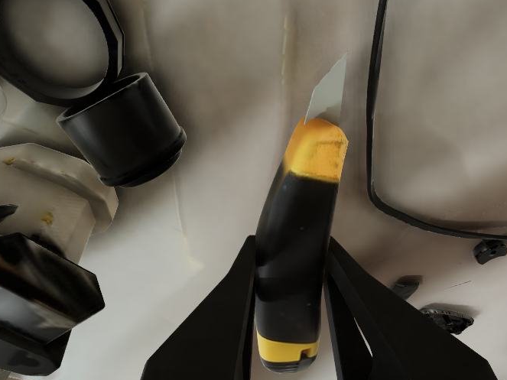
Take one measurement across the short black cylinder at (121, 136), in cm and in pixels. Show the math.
Real size ≈ 3.0 cm
Opposite edges: (86, 159), (168, 107)
Size in the image = √((168 - 86)² + (159 - 107)²) = 97 px
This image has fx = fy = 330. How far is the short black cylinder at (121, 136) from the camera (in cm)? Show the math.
Distance = focal length · real size / size in the image = 330 · 3.0 / 97 = 10.2 cm
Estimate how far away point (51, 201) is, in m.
0.12
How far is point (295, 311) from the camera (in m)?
0.14
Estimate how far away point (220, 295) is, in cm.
9.4
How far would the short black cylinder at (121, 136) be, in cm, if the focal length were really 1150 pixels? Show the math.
Distance = focal length · real size / size in the image = 1150 · 3.0 / 97 = 35.6 cm
